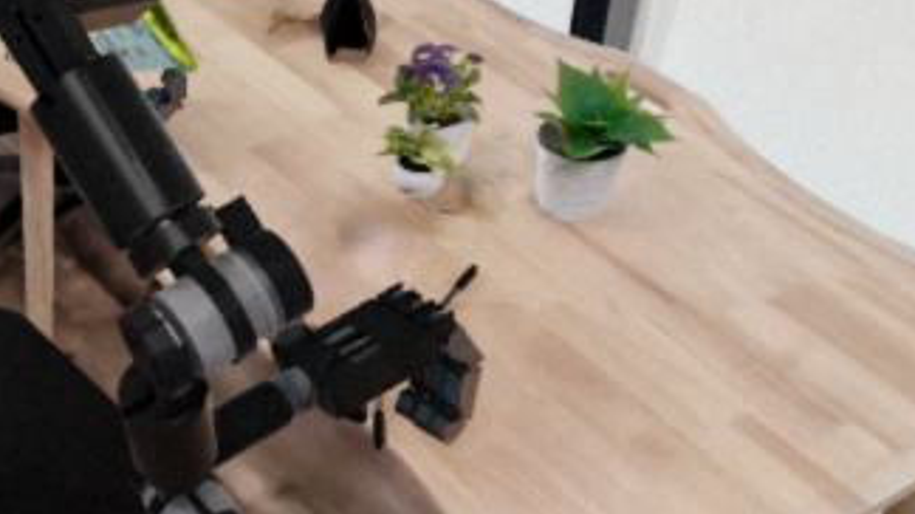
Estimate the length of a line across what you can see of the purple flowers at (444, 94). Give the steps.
Physical span ≈ 11.9 cm
Opposite edges: (398, 68), (479, 115)
Span in pixels = √((479 − 398)² + (115 − 68)²) = 94 px
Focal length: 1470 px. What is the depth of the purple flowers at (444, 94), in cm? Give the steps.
Depth = focal length × physical span ÷ span in pixels = 1470 × 11.9 ÷ 94 = 186.1 cm
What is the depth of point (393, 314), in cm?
143.8
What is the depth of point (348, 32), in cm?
206.8
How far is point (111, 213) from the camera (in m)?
1.09
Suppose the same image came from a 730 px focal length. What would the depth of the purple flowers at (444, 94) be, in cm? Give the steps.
Depth = focal length × physical span ÷ span in pixels = 730 × 11.9 ÷ 94 = 92.4 cm
